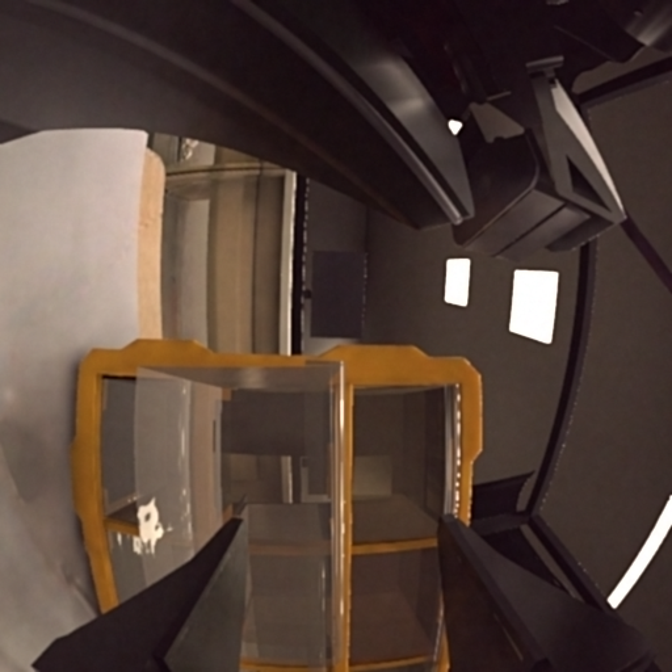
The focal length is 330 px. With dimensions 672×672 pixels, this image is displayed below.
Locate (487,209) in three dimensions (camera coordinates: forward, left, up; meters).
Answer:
(0.076, -0.039, 0.033)

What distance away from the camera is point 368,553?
0.20 metres

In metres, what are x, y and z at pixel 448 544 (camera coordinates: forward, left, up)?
(0.087, -0.035, -0.066)

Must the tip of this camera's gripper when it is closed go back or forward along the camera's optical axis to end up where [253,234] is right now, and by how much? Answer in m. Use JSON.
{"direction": "forward", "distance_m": 1.454}

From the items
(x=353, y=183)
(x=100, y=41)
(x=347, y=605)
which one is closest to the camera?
(x=100, y=41)

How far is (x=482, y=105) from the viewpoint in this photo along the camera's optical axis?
1.41 inches

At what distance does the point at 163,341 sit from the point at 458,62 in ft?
0.75

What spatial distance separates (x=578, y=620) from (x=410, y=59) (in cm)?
148.0

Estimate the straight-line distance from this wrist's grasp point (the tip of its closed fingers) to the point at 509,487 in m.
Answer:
1.83

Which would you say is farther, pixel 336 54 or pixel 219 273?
pixel 219 273

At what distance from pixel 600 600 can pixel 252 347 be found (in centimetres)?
200.6

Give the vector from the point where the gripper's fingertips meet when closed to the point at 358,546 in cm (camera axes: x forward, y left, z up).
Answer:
(10.2, -1.3, -7.3)

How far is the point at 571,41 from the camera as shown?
699 mm

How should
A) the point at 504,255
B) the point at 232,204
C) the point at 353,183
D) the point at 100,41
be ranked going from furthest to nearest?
the point at 232,204 > the point at 504,255 > the point at 353,183 > the point at 100,41

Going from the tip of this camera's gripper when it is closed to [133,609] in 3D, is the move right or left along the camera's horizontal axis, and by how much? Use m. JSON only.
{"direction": "left", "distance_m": 0.048}

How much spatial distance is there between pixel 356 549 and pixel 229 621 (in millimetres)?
155

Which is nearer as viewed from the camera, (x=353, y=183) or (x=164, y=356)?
(x=353, y=183)

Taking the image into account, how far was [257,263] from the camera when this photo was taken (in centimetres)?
158.1

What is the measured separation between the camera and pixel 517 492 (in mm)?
1509

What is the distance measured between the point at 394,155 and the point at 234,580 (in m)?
0.11

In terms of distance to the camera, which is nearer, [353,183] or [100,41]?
[100,41]

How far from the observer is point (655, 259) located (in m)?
0.08

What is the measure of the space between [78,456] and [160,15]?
27.4 cm

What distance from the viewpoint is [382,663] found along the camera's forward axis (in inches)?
6.95

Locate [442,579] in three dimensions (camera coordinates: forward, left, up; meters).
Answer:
(0.086, -0.035, -0.081)

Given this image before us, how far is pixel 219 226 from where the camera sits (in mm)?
1529

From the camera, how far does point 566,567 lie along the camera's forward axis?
0.96 m
